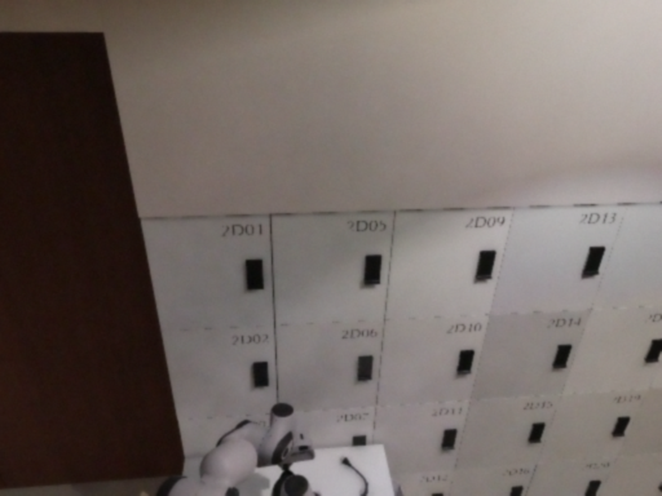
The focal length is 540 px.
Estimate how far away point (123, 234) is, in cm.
211.3
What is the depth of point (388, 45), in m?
1.39
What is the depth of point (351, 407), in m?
2.11
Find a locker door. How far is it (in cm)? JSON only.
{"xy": [460, 266], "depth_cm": 180.5}
